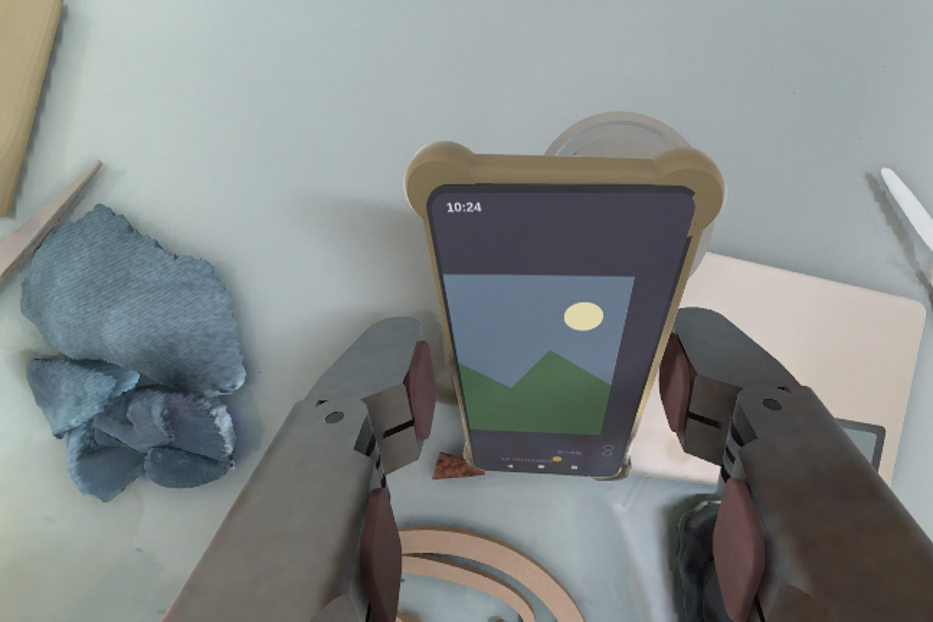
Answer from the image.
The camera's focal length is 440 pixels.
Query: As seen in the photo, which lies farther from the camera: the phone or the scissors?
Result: The scissors.
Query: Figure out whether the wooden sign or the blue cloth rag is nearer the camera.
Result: The blue cloth rag.
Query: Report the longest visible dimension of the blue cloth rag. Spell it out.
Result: One hundred twenty-three millimetres.
